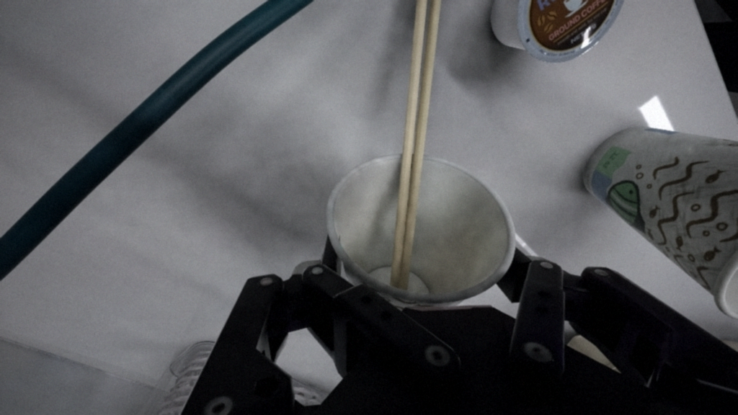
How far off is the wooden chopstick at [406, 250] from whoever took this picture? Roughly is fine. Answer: 16 centimeters
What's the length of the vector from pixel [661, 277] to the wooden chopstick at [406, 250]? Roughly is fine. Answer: 31 centimeters
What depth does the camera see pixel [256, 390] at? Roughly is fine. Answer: 7 centimeters
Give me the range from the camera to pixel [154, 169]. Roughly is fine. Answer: 21 centimeters
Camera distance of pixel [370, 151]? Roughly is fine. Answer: 21 centimeters
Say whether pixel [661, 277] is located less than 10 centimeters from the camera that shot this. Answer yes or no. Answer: No
